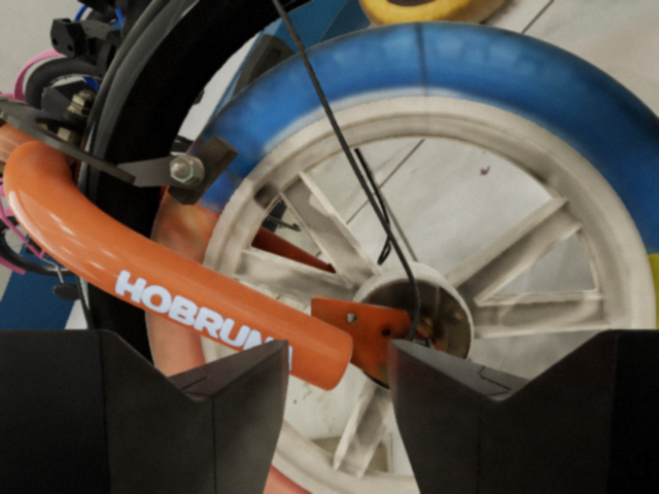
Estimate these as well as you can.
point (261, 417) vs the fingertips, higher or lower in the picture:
lower
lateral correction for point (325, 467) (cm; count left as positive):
+0.4
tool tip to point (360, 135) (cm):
10.5
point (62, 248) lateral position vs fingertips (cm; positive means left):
+9.1
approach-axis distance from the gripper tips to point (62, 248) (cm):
2.5
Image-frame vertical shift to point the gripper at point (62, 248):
up
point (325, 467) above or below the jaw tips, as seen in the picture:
below
